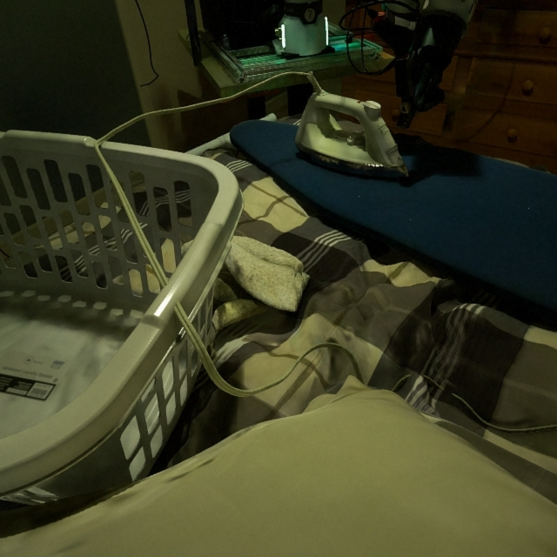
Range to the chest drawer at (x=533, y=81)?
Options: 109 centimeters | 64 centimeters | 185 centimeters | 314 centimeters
185 centimeters
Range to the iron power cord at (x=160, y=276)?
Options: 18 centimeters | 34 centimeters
34 centimeters
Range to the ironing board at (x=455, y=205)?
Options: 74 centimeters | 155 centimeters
74 centimeters
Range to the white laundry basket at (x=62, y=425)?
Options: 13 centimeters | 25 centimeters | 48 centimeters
25 centimeters
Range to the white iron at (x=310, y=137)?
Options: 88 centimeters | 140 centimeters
88 centimeters
